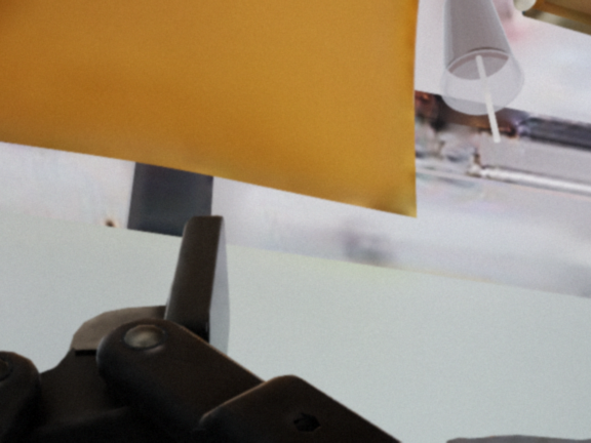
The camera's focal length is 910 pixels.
| depth of the translucent grey cup at pixel (472, 23) | 105.1 centimetres |
| depth of the spot at pixel (160, 378) | 10.4 centimetres |
| depth of the spot at pixel (403, 22) | 72.4 centimetres |
